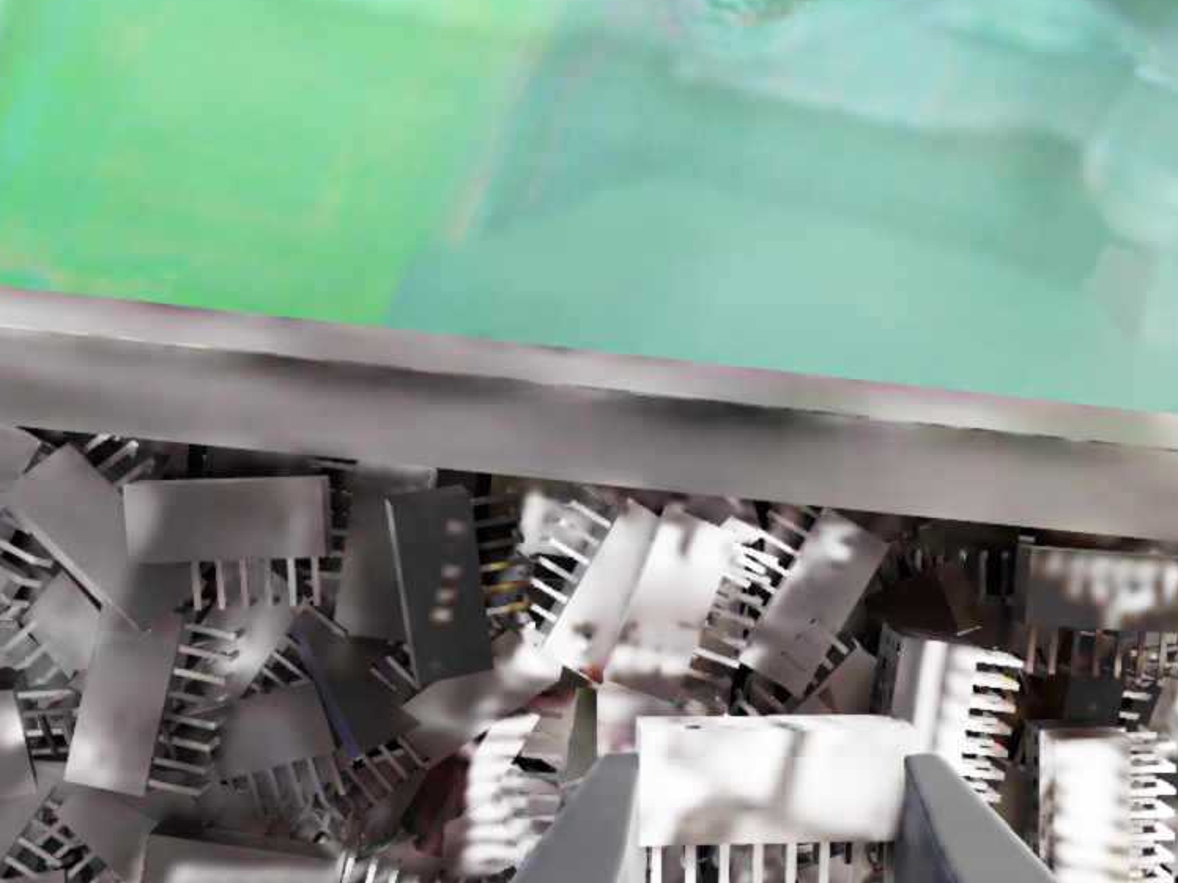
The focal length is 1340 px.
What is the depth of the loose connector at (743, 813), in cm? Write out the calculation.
Physical span ~ 2.0 cm
Edges: (639, 814), (903, 812)
Span in the image = sqrt((903 - 639)**2 + (814 - 812)**2) = 264 px
Distance from the camera = focal length * physical span / span in the image = 1340 * 2.0 / 264 = 10.2 cm
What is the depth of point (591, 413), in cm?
7.9
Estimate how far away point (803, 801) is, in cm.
9.9
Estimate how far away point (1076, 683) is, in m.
0.16
